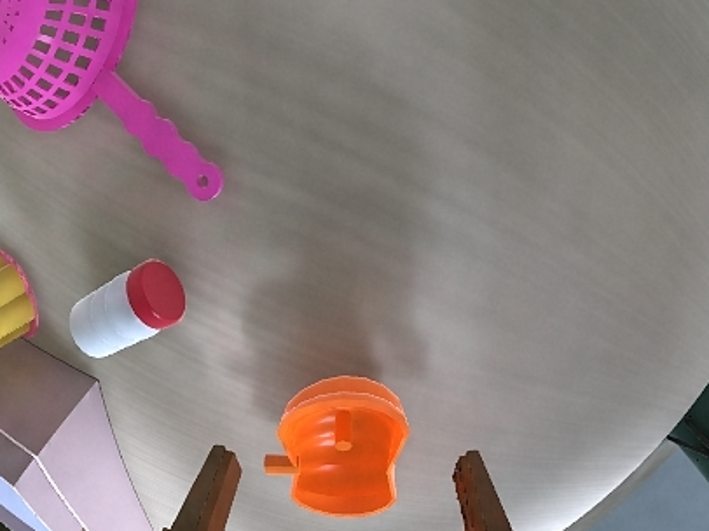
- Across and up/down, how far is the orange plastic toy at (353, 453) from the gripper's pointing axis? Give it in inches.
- 0.1 inches to the right, 0.8 inches down
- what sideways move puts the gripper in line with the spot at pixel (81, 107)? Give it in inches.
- 3.4 inches to the left
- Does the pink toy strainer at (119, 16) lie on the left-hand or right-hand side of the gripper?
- Left
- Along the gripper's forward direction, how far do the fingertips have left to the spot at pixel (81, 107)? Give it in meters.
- About 0.025 meters
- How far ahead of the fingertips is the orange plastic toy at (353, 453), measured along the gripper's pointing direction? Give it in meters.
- About 0.022 meters
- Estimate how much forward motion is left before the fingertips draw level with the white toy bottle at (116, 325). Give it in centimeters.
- About 0.6 centimeters
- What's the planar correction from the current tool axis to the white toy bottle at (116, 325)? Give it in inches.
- 2.7 inches to the left, 1.8 inches up
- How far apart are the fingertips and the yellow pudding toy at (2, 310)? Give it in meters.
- About 0.150 meters
